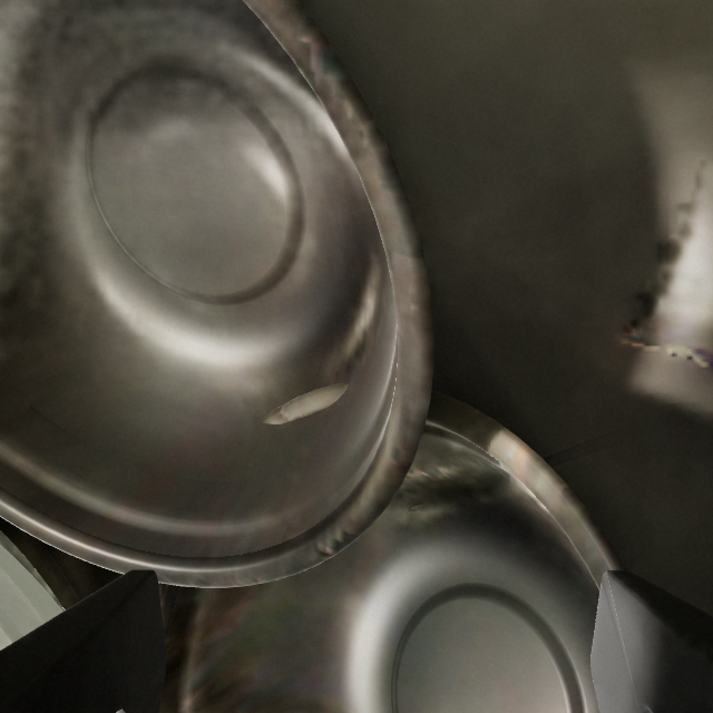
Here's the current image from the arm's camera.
camera depth of the surface at (462, 379) (mm): 192
camera depth of the surface at (155, 273) (mm): 207
camera depth of the surface at (658, 251) (mm): 159
camera depth of the surface at (608, 685) (mm): 85
camera depth of the surface at (692, 435) (mm): 177
